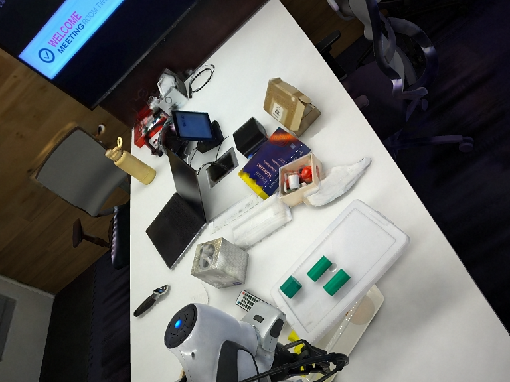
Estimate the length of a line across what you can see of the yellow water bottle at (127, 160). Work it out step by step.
Actual size ≈ 24.8 cm
Endpoints: (114, 147), (151, 182)
Apparent size = √((151 - 114)² + (182 - 147)²) = 51 px
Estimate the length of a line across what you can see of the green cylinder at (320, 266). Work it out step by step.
Actual size ≈ 6.0 cm
Endpoints: (310, 277), (328, 259)
Apparent size = √((328 - 310)² + (277 - 259)²) = 25 px
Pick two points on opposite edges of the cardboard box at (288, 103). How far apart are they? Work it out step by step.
Actual size ≈ 14.2 cm
Endpoints: (276, 119), (299, 90)
Apparent size = √((299 - 276)² + (119 - 90)²) = 37 px
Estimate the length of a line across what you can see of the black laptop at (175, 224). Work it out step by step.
Actual size ≈ 40.7 cm
Endpoints: (166, 265), (190, 166)
Apparent size = √((190 - 166)² + (265 - 166)²) = 102 px
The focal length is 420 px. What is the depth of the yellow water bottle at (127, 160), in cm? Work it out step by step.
Distance from the camera = focal length × actual size / apparent size = 420 × 24.8 / 51 = 204.2 cm
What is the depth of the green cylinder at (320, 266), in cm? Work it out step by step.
Distance from the camera = focal length × actual size / apparent size = 420 × 6.0 / 25 = 100.8 cm
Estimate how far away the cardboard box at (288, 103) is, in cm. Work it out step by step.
Distance from the camera = focal length × actual size / apparent size = 420 × 14.2 / 37 = 161.2 cm
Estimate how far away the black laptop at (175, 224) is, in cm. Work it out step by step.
Distance from the camera = focal length × actual size / apparent size = 420 × 40.7 / 102 = 167.6 cm
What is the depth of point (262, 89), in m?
1.89
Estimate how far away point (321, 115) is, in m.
1.52
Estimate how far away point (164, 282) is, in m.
1.62
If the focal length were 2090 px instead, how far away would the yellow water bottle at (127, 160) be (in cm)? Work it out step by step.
Distance from the camera = focal length × actual size / apparent size = 2090 × 24.8 / 51 = 1016.3 cm
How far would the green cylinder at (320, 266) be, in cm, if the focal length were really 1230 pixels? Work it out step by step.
Distance from the camera = focal length × actual size / apparent size = 1230 × 6.0 / 25 = 295.2 cm
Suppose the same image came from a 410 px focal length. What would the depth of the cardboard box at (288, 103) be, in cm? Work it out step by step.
Distance from the camera = focal length × actual size / apparent size = 410 × 14.2 / 37 = 157.4 cm
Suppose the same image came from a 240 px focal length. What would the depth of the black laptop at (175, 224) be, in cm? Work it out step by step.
Distance from the camera = focal length × actual size / apparent size = 240 × 40.7 / 102 = 95.8 cm
